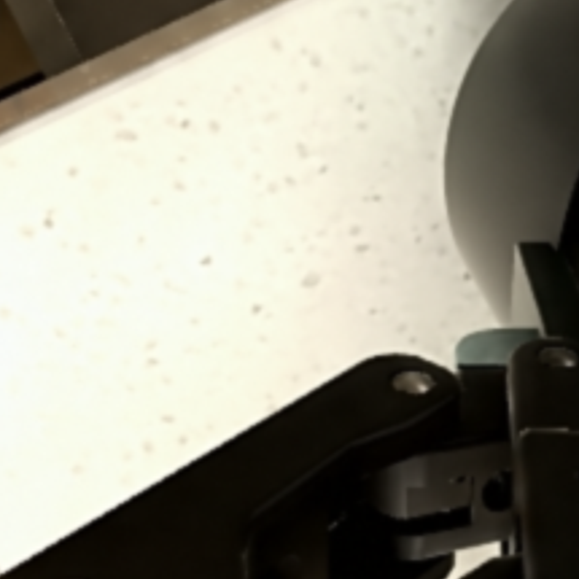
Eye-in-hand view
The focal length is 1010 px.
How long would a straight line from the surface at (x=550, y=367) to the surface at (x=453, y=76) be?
around 15.6 centimetres
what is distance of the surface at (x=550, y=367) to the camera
around 11.9 centimetres
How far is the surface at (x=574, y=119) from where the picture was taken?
around 16.0 centimetres
